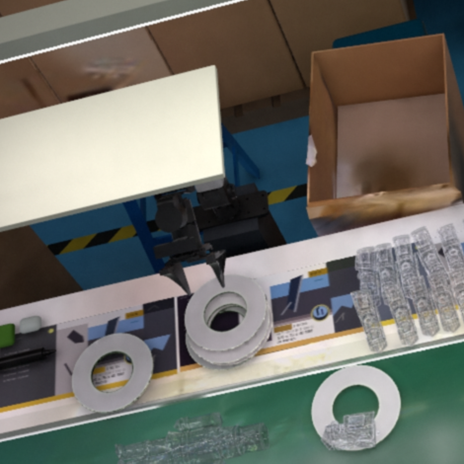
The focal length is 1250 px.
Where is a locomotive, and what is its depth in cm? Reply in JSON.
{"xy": [404, 317], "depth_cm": 270.9}
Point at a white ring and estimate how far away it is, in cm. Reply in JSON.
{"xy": [360, 376], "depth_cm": 272.1}
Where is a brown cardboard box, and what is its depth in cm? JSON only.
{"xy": [381, 107], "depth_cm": 330.5}
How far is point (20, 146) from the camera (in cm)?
248.1
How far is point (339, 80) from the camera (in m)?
3.254
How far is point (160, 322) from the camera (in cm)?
293.3
